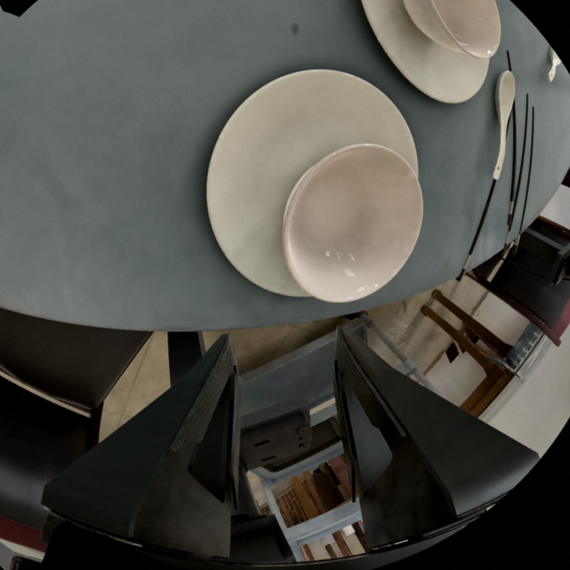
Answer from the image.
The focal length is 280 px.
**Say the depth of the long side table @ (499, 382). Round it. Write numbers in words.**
one hundred nine centimetres

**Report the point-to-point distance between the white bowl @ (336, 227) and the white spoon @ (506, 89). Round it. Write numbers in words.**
thirty-two centimetres

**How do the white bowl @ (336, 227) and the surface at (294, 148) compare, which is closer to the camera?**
the surface at (294, 148)

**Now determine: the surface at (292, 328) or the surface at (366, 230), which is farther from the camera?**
the surface at (292, 328)

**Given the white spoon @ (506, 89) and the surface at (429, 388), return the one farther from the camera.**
the surface at (429, 388)

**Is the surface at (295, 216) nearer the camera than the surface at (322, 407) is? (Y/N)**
Y

